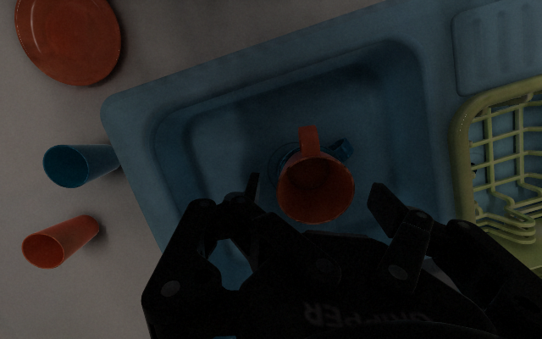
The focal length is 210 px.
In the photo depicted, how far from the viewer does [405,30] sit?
0.440ft

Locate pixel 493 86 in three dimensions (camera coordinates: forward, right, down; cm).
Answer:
(14.1, 15.2, -5.7)

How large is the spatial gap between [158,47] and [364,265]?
26.5cm

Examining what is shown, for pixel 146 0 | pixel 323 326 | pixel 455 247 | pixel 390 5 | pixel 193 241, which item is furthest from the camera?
pixel 146 0

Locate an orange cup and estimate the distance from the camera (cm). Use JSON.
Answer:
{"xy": [323, 183], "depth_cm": 19.5}

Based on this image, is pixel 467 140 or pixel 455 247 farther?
pixel 467 140

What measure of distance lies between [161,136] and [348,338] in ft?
0.535

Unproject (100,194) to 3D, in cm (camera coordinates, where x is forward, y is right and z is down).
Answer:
(25.1, -20.7, 3.0)

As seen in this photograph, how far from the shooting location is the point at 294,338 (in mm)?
56

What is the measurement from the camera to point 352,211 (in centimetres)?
22.9

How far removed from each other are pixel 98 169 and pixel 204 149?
0.344ft

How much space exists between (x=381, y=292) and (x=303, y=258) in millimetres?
28

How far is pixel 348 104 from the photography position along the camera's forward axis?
203 millimetres

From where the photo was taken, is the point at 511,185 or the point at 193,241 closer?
the point at 193,241

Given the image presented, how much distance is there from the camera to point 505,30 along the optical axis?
134 millimetres

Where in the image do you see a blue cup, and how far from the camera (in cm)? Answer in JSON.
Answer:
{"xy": [79, 173], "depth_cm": 21.6}

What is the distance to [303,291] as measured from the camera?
0.226ft

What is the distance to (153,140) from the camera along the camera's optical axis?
147mm

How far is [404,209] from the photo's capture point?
120 millimetres
